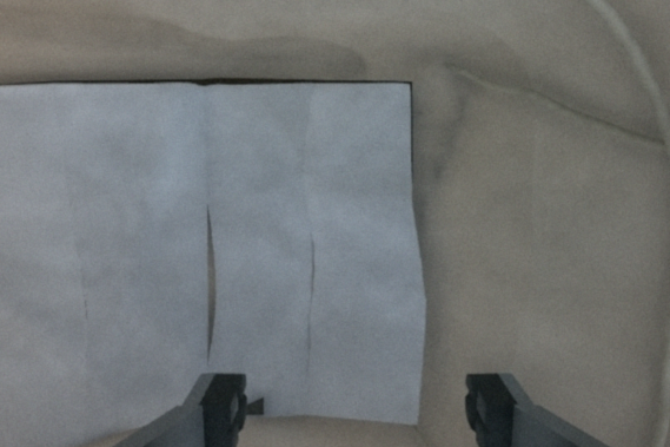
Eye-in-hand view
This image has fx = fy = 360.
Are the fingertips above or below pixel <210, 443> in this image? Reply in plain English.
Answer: The fingertips appear above pixel <210, 443> in the image.
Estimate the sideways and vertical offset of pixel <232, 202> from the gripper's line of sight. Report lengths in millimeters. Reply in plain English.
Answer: Shift it 66 mm to the left and 51 mm up.
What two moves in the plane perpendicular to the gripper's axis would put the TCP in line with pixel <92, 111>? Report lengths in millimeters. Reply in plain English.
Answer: To line the gripper up with pixel <92, 111> in its own frame, it should move 118 mm to the left and 99 mm up.
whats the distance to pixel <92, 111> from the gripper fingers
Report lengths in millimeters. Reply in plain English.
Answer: roughly 161 mm
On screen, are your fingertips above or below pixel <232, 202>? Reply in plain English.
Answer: In the image, the fingertips are below pixel <232, 202>.
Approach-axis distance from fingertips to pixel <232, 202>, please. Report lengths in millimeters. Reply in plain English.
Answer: 81 mm forward.
